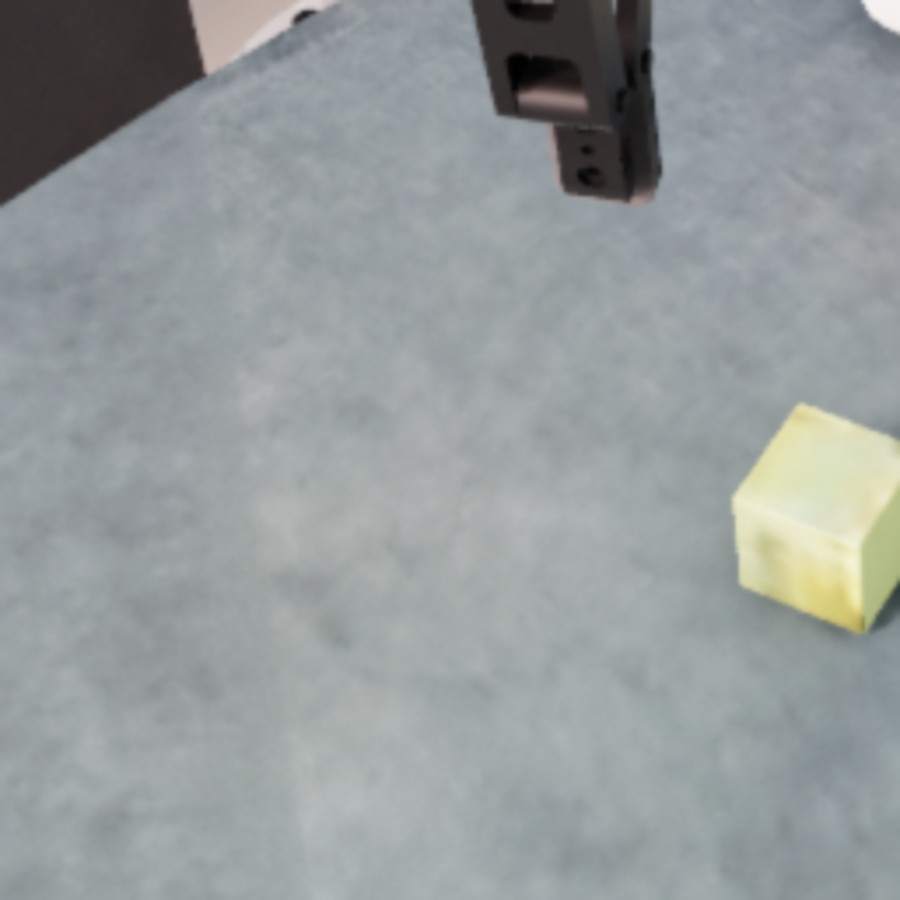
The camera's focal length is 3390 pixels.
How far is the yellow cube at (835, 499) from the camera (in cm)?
82.6
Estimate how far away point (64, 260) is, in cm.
93.7
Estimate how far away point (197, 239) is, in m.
0.94
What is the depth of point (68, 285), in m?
0.93
